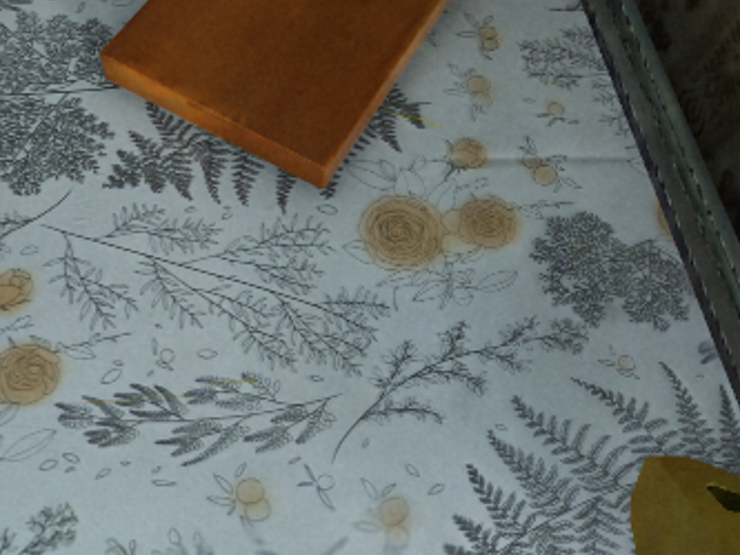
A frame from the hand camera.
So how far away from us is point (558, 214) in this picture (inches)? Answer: 15.5 inches.
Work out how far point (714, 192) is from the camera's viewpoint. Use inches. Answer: 18.3 inches.
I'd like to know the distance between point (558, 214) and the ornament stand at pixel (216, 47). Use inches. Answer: 7.3 inches.
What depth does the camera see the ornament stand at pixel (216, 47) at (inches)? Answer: 15.4 inches.
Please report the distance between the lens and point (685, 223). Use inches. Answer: 16.4 inches.
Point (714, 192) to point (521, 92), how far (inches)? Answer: 5.3 inches.
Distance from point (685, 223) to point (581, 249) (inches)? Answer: 2.7 inches.
